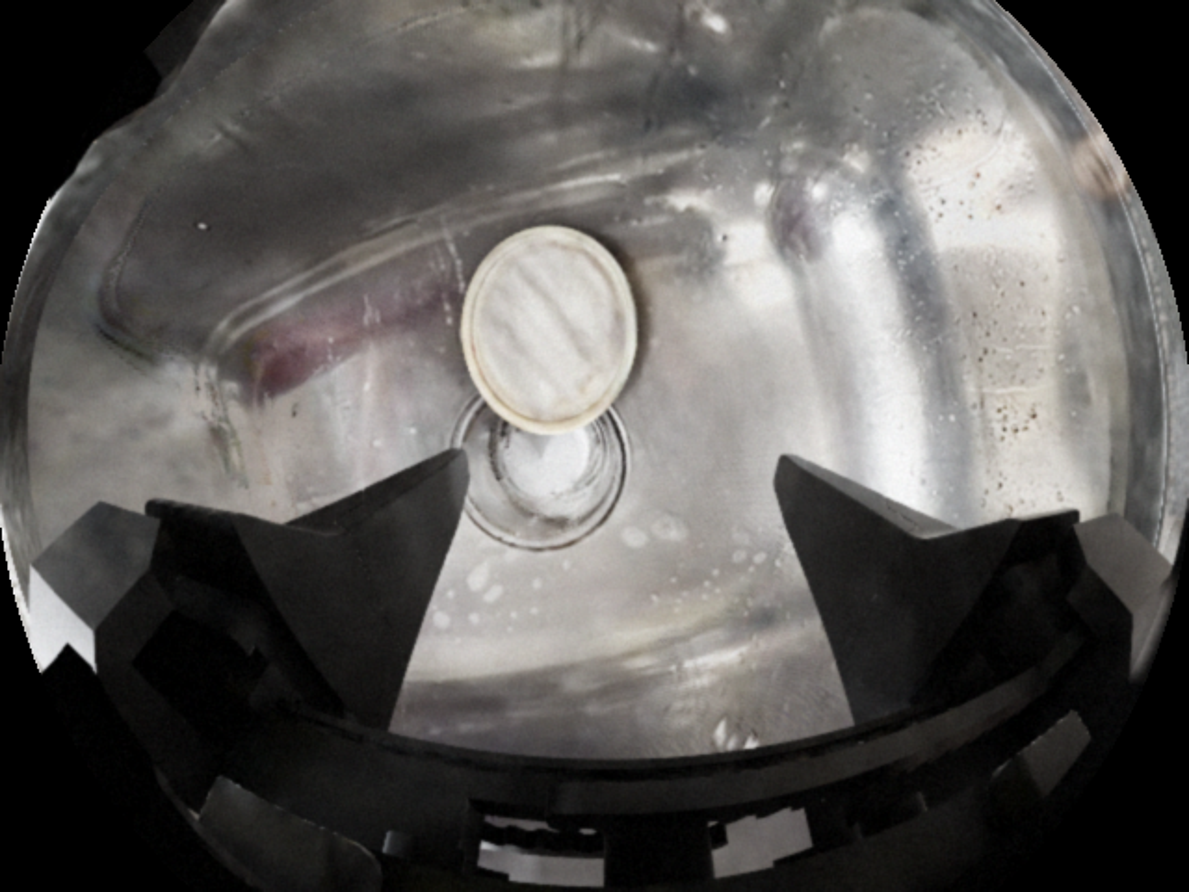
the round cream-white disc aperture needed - 9 cm.
